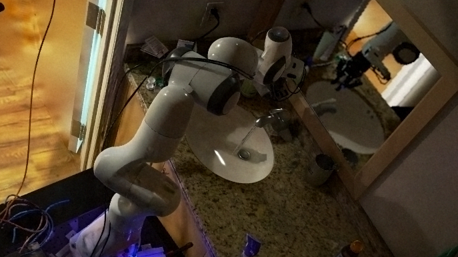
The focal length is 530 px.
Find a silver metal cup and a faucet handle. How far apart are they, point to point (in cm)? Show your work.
Silver metal cup: at (318, 164), depth ≈ 196.9 cm
Faucet handle: at (285, 114), depth ≈ 201.3 cm
Offset in the image plane ≈ 22.1 cm
Depth offset = 201.3 - 196.9 = 4.4 cm
Total distance = sqrt(offset in the image plane^2 + depth offset^2) = sqrt(22.1^2 + 4.4^2) = 22.5 cm
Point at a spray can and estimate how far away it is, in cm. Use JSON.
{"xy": [343, 254], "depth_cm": 163.7}
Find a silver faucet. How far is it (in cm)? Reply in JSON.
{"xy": [285, 132], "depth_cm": 206.2}
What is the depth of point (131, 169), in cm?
136.2
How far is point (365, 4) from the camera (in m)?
1.685
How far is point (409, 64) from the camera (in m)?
1.571
